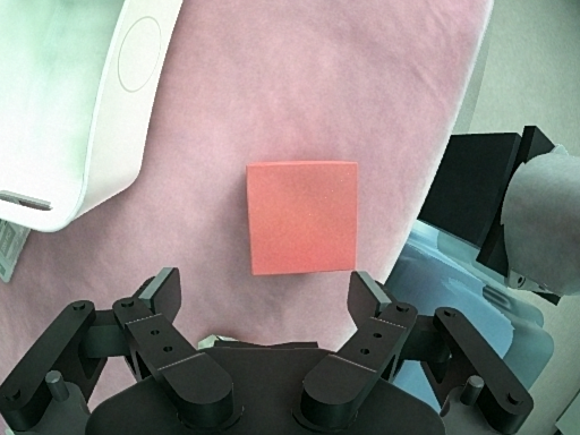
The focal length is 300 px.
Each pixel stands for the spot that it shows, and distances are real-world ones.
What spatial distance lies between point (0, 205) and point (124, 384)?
10.21 inches

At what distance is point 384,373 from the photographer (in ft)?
0.265

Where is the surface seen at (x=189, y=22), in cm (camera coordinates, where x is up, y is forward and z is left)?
(17.5, 21.4, 8.6)

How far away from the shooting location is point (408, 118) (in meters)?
0.248

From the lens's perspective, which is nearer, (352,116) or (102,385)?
(352,116)

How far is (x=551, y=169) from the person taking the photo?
221 mm

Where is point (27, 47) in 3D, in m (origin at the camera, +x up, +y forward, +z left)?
(0.168, 0.169, 0.243)

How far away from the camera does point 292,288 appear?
271 millimetres

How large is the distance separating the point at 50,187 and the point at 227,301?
0.641 ft

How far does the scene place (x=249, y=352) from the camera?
0.076 meters

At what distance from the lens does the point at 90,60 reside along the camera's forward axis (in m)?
0.208

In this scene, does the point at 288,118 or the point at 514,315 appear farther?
the point at 514,315

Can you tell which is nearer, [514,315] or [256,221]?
[256,221]

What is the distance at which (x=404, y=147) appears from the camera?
25.3 centimetres

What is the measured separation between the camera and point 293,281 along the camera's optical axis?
0.270m

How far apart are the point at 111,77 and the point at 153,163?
0.376 feet

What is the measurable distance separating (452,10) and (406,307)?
0.309m
